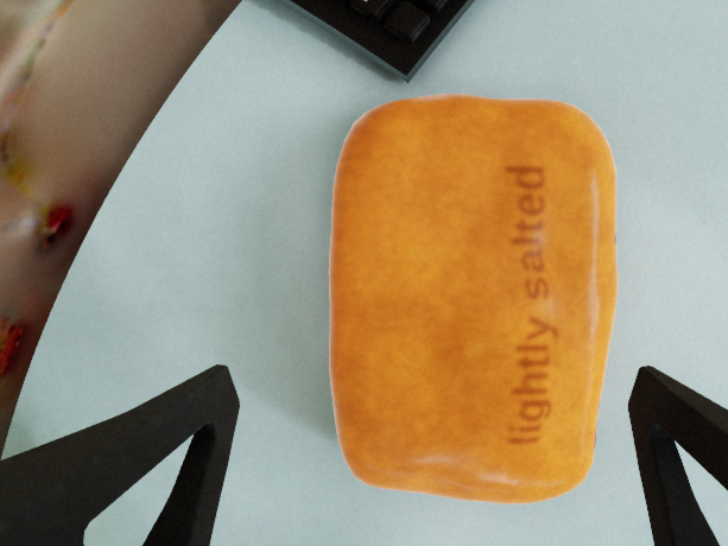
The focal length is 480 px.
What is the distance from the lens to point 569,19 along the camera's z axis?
18.9 cm

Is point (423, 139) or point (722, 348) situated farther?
point (722, 348)

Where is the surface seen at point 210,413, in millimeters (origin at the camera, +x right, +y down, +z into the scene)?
(-36, 33, 104)

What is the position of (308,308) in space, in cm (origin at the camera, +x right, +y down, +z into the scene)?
(-2.6, 1.6, 21.9)

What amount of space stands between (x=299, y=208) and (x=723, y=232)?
0.205 m

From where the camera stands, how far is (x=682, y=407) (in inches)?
2.98

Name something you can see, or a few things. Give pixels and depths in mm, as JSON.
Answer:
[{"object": "orange packet", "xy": [447, 397], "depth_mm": 141}]

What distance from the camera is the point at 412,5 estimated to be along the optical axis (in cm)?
19.0

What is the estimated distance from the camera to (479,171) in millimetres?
137

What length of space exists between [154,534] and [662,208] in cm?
22.7

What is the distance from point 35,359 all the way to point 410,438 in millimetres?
251

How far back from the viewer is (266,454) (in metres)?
0.228

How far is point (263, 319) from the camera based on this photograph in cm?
22.3

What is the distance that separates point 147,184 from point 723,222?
29.2cm

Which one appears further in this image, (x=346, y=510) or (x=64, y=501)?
(x=346, y=510)

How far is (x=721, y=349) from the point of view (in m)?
0.186

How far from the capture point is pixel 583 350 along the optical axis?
13.3 cm

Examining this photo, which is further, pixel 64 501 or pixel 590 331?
pixel 590 331
